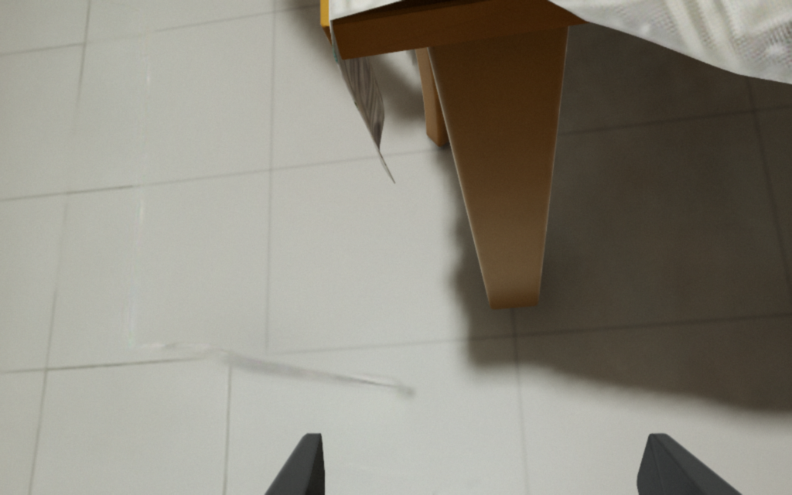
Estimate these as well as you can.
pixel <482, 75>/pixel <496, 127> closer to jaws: pixel <482, 75>
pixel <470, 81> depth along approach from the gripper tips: 25.4 cm
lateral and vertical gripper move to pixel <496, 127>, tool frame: right 4.4 cm, down 4.9 cm
